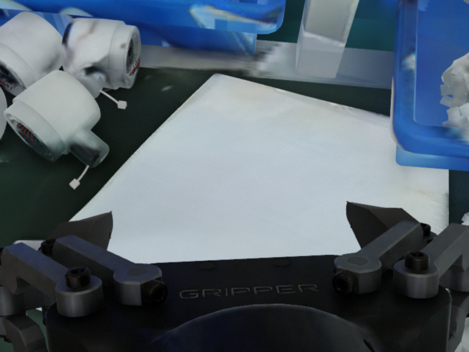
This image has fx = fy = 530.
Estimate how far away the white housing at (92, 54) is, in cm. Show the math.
True span ≈ 7.2 cm
Edges: (61, 44), (138, 70)
Span in pixels = √((138 − 61)² + (70 − 44)²) = 81 px
Depth = focal length × true span ÷ span in pixels = 530 × 7.2 ÷ 81 = 47.1 cm
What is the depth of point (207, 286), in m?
0.128
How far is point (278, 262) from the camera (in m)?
0.141
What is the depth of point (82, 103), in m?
0.418
